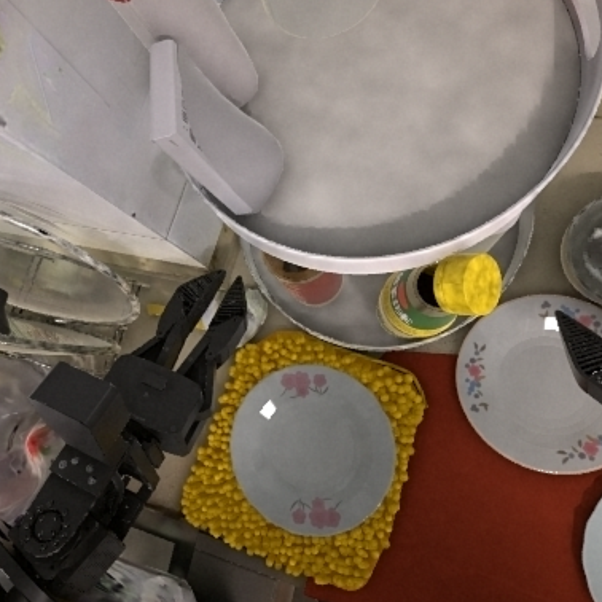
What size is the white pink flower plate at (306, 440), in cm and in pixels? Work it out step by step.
Physical size ≈ 17.2 cm
Edges: (312, 364), (312, 536)
Size in the image = 536 − 364 = 172 px
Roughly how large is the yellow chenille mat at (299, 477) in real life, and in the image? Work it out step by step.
Physical size ≈ 24.0 cm
Edges: (268, 566), (345, 348)
Size in the image = √((345 − 268)² + (566 − 348)²) = 231 px
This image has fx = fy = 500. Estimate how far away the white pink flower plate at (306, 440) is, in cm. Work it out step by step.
Depth = focal length × physical size / size in the image = 500 × 17.2 / 172 = 50.0 cm
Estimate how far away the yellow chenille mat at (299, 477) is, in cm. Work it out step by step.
Depth = focal length × physical size / size in the image = 500 × 24.0 / 231 = 51.9 cm
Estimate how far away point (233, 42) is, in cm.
27.7
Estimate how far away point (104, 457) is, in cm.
31.6
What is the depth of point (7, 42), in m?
0.239
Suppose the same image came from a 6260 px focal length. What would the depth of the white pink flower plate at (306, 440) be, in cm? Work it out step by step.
Depth = focal length × physical size / size in the image = 6260 × 17.2 / 172 = 626.0 cm
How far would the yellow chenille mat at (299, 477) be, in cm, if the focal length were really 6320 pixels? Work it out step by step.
Depth = focal length × physical size / size in the image = 6320 × 24.0 / 231 = 656.6 cm
